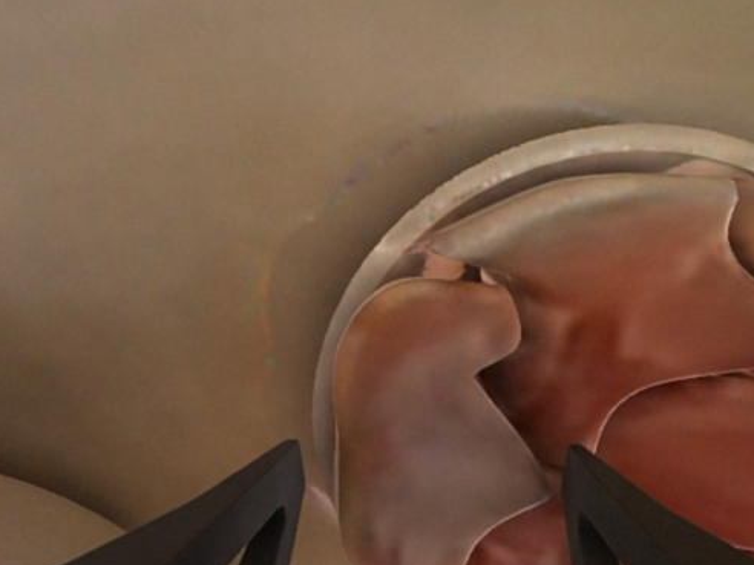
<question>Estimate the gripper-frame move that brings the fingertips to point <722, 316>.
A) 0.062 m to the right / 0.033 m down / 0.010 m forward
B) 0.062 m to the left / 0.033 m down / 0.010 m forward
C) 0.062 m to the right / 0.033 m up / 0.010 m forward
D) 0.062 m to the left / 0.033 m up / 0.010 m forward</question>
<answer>C)</answer>
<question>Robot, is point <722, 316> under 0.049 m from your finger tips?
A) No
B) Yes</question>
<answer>A)</answer>
